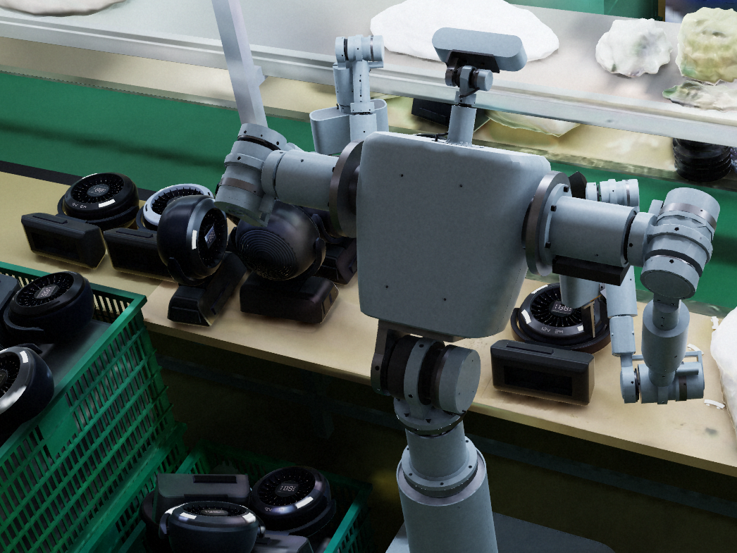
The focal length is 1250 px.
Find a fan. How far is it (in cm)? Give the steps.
Location: (108, 197)
Edge pixels: (38, 254), (137, 193)
Span in pixels = sqrt((137 - 38)^2 + (254 - 193)^2) = 116 px
Physical span ≈ 28.1 cm
Distance from the camera = focal length * physical span / span in pixels = 1250 * 28.1 / 116 = 302.8 cm
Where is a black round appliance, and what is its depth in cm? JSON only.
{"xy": [295, 251], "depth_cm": 262.5}
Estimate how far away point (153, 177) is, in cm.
331.4
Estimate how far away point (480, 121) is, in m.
3.28
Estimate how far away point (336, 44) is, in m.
2.44
